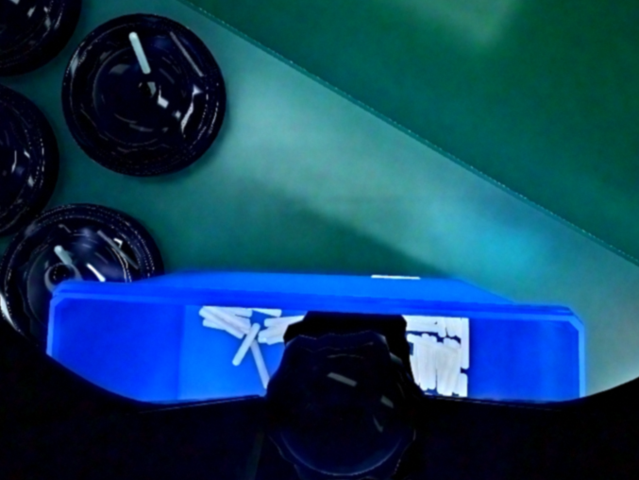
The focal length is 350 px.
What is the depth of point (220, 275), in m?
0.128
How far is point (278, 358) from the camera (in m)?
0.138
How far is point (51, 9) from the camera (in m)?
0.135
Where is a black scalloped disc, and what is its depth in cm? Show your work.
Location: (329, 448)
Opposite edges: (262, 411), (421, 403)
Size in the image = sqrt((421 - 262)^2 + (411 - 403)^2) = 159 px
True size ≈ 4.5 cm
Depth = focal length * true size / size in the image = 350 * 4.5 / 159 = 9.9 cm
